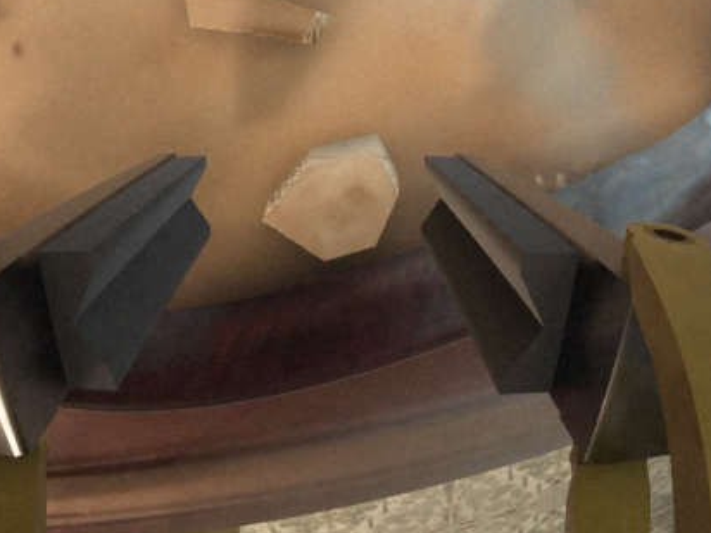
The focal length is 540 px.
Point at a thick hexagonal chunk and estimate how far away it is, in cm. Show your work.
Location: (327, 195)
Edge pixels: (305, 248), (377, 136)
Apparent size = √((377 − 305)² + (248 − 136)²) = 133 px
Actual size ≈ 3.8 cm
Distance = focal length × actual size / apparent size = 540 × 3.8 / 133 = 15.4 cm
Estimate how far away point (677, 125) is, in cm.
15.7
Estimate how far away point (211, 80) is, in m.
0.14
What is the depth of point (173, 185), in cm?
9.5
